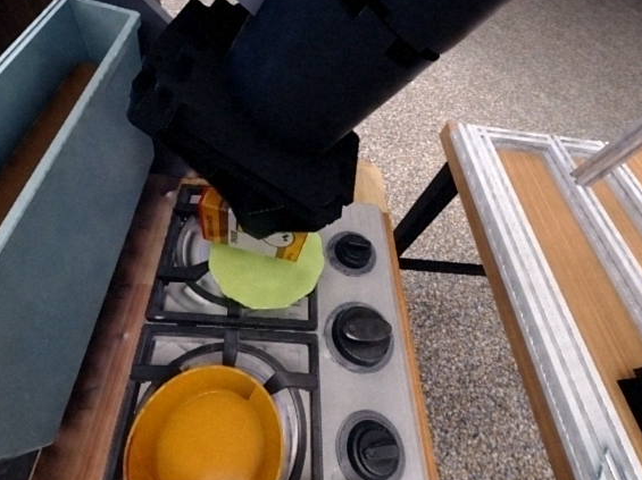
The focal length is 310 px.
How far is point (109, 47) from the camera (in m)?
0.21
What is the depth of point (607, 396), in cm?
25.4
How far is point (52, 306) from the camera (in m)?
0.15
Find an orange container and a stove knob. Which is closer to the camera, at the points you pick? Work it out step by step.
Orange container: pixel (226, 434), depth: about 19.6 cm
Stove knob: pixel (353, 255), depth: about 28.4 cm
Depths: 19.6 < 28.4
Answer: orange container
